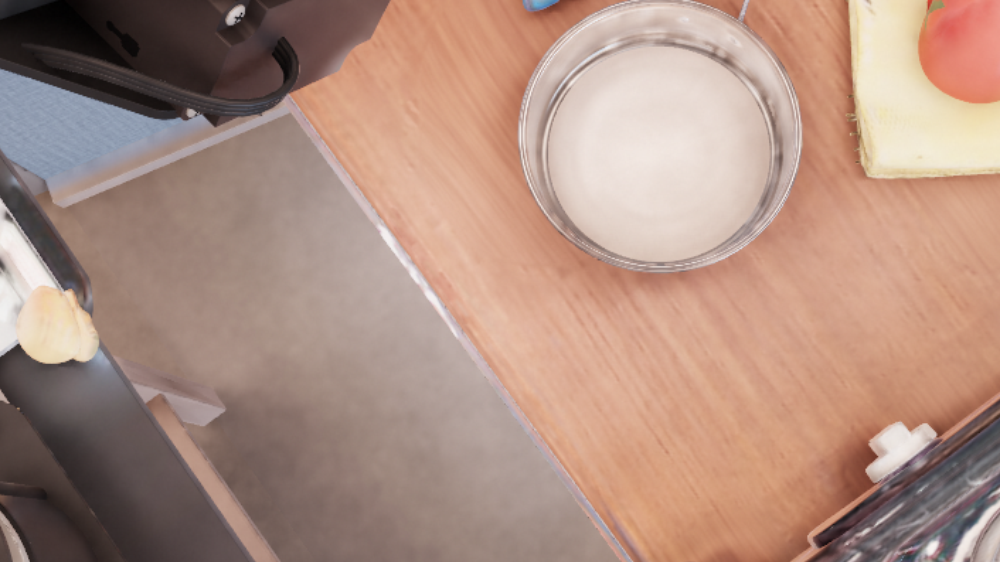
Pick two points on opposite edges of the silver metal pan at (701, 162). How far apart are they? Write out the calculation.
True span ≈ 8.7 cm
Opposite edges: (626, 1), (793, 184)
Apparent span = √((793 − 626)² + (184 − 1)²) = 248 px
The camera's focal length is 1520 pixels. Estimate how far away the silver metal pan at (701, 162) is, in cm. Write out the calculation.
Depth = focal length × true span ÷ apparent span = 1520 × 8.7 ÷ 248 = 53.3 cm
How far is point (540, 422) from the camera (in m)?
0.55
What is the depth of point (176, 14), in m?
0.25
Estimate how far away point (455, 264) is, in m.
0.55
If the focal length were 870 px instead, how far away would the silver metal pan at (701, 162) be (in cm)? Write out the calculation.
Depth = focal length × true span ÷ apparent span = 870 × 8.7 ÷ 248 = 30.5 cm
